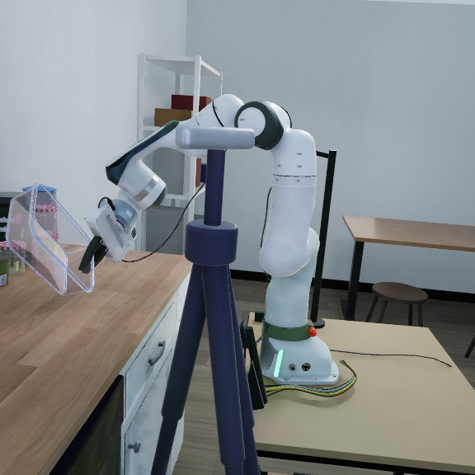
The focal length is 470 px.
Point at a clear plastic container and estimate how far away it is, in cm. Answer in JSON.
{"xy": [49, 256], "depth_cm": 105.5}
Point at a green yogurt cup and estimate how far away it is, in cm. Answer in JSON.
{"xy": [1, 268], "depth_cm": 136.4}
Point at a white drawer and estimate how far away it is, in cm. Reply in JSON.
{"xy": [148, 364], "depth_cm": 130.8}
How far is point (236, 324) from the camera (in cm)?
67.8
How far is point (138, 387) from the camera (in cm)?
123.0
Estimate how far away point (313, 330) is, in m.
1.220
